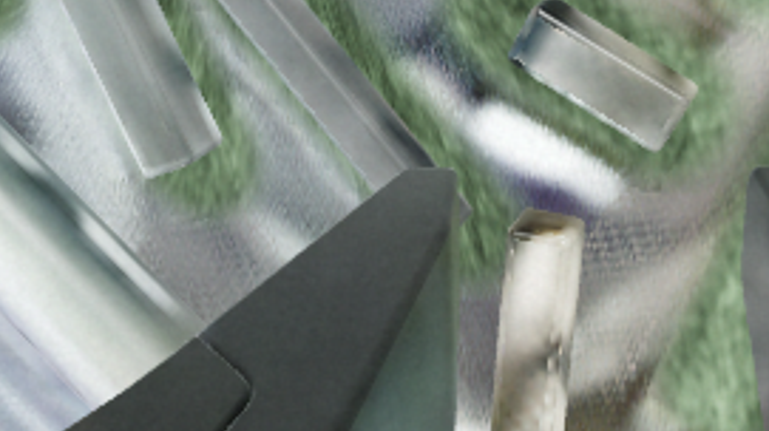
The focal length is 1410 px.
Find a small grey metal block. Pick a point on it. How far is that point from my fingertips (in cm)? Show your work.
Where the fingertips would meet: pixel (600, 231), depth ≈ 11.1 cm
Small grey metal block: pixel (560, 46), depth ≈ 17.8 cm
Ahead = object depth - fingertip depth = 17.8 - 11.1 = 6.7 cm
Right of the fingertips ≈ -0.2 cm
Down from the fingertips ≈ -1.7 cm
Total distance = √(ahead² + right² + down²) = √(6.7² + (-0.2)² + (-1.7)²) = 6.9 cm
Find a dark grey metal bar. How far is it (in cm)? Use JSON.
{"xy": [347, 89], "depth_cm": 18.9}
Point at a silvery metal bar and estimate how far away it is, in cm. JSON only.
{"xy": [177, 126], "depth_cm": 19.6}
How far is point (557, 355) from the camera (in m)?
0.190
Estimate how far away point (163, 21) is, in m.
0.200
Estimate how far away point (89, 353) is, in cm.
19.8
